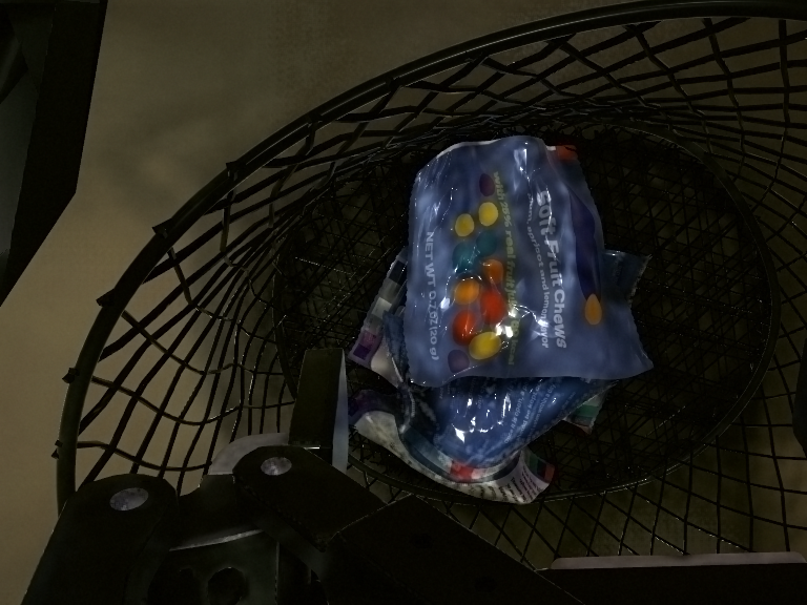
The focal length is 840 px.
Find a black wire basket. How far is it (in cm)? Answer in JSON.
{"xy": [427, 67], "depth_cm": 12.9}
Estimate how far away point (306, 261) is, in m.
0.249
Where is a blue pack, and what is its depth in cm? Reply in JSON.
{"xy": [510, 204], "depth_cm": 21.7}
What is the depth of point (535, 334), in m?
0.220
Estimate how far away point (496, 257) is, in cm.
22.1
